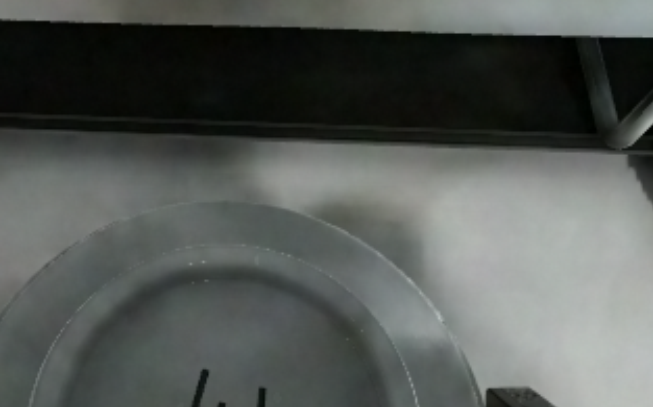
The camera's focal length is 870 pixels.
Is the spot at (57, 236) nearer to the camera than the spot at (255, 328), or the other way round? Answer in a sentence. Of the spot at (255, 328) and the spot at (57, 236), the lower depth value goes to the spot at (255, 328).
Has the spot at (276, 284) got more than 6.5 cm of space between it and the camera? yes
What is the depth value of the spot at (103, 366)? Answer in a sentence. The depth of the spot at (103, 366) is 11.8 cm.
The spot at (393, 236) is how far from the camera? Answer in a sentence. The spot at (393, 236) sits 23.8 cm from the camera.
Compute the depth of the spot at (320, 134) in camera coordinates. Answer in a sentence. The z-distance from the camera to the spot at (320, 134) is 23.8 cm.
